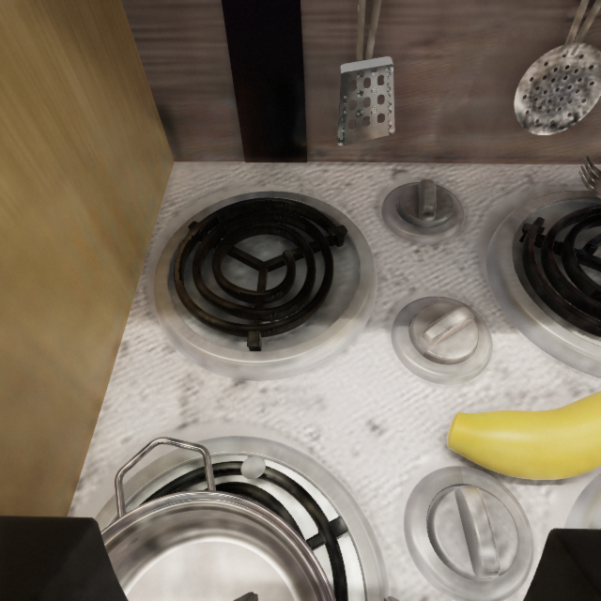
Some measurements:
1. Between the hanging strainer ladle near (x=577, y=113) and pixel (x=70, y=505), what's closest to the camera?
pixel (x=70, y=505)
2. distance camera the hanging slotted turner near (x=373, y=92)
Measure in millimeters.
248
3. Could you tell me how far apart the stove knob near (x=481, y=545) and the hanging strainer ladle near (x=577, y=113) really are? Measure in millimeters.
233
